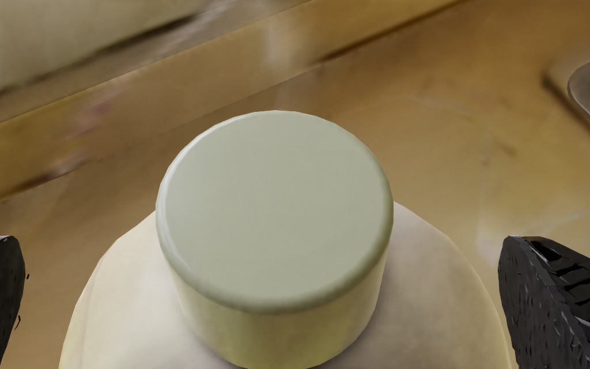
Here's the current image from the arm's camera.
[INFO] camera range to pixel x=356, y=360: 11.9 centimeters
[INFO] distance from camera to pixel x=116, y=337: 12.7 centimeters
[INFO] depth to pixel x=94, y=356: 13.2 centimeters
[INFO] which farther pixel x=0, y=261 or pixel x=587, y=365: pixel x=0, y=261
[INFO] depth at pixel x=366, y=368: 12.0 centimeters
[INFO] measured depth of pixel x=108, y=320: 13.1 centimeters
